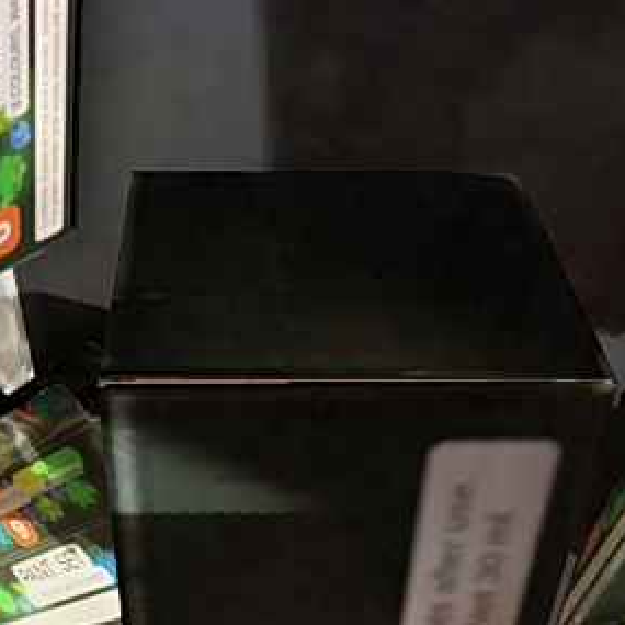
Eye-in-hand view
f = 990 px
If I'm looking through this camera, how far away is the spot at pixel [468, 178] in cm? 10.8
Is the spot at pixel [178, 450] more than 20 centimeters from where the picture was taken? no
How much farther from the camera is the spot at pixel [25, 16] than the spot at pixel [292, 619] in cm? 15.2
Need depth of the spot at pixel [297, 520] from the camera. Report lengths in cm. 9.1
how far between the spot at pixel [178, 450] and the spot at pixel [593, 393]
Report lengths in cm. 3.5
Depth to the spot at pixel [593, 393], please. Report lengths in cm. 8.4
